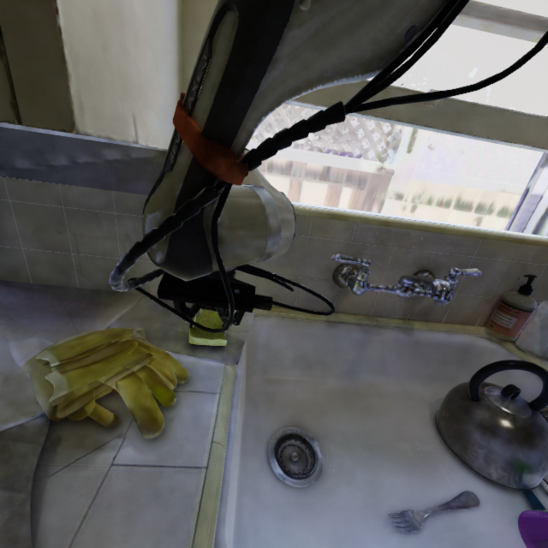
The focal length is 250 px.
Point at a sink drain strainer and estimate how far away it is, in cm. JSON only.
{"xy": [291, 448], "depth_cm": 53.6}
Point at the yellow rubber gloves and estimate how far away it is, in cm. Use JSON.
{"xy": [118, 361], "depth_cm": 37.0}
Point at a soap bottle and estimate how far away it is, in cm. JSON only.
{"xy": [513, 318], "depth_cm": 65.3}
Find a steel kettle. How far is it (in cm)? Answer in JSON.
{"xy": [461, 423], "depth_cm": 52.7}
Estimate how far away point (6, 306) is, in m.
0.528
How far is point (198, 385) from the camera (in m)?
0.410
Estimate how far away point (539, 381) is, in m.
0.577
